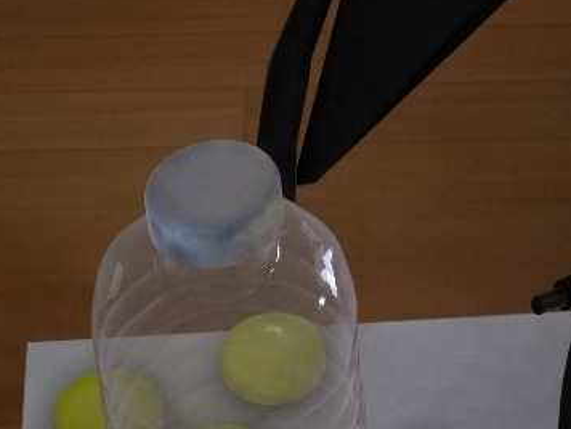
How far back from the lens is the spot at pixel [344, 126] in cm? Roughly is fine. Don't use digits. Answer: seventy-five centimetres
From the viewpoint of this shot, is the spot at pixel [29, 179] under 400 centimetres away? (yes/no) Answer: yes
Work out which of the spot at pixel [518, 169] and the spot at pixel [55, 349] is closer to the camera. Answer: the spot at pixel [55, 349]
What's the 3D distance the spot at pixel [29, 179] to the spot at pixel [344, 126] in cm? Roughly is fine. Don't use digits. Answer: ninety-eight centimetres
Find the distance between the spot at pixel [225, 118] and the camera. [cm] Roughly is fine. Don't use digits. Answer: one hundred seventy-four centimetres
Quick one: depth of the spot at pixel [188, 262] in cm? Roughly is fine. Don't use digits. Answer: fifty-five centimetres
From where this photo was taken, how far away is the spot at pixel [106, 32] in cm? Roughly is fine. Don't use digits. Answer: one hundred eighty-one centimetres
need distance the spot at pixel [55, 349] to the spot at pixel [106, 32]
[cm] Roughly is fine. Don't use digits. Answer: one hundred four centimetres
